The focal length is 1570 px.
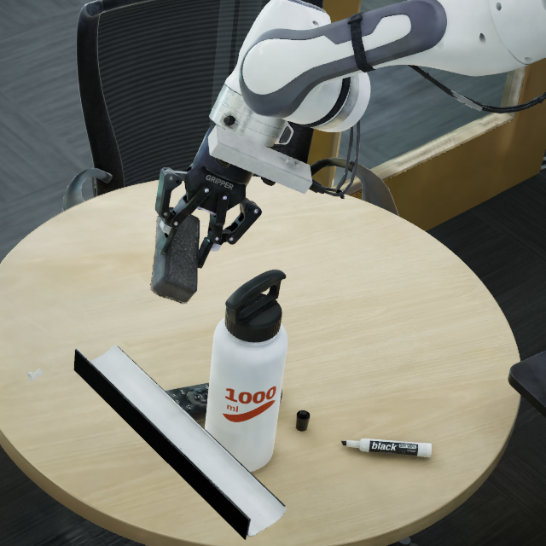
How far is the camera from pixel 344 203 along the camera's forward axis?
2.456m

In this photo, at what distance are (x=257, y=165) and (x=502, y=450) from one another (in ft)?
1.756

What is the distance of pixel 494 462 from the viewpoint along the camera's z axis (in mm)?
2063

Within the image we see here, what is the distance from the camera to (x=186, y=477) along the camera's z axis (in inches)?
66.49

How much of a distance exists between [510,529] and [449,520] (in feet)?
0.372

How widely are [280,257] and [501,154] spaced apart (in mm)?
1346

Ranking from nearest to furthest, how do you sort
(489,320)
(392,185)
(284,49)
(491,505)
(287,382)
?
(284,49) → (287,382) → (489,320) → (491,505) → (392,185)

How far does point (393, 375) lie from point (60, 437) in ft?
1.539

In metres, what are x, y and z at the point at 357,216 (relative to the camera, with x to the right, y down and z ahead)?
(0.132, -0.088, 2.434)

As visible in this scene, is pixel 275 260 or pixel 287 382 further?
pixel 275 260

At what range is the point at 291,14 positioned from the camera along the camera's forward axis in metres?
1.878

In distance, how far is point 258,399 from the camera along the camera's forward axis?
1.912m

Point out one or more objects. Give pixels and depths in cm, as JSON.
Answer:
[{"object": "white marker", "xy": [371, 447], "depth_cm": 203.4}, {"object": "white water bottle", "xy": [249, 382], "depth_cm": 189.0}]

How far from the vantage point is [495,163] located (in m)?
3.563

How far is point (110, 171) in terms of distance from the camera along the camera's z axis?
8.518ft

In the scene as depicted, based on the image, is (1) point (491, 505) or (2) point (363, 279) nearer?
(2) point (363, 279)

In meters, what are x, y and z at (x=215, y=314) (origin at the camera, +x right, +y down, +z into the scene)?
(-0.082, 0.059, 2.225)

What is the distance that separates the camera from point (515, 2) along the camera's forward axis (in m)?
1.673
